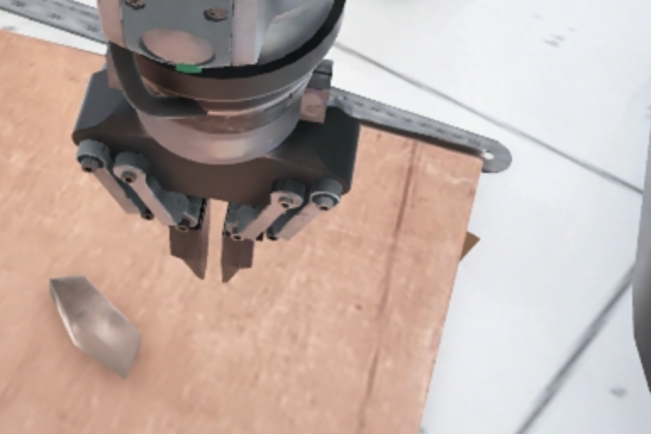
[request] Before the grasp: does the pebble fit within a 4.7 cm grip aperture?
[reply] yes
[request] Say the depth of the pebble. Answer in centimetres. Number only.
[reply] 52.2
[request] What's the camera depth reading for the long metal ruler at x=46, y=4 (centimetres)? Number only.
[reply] 75.0
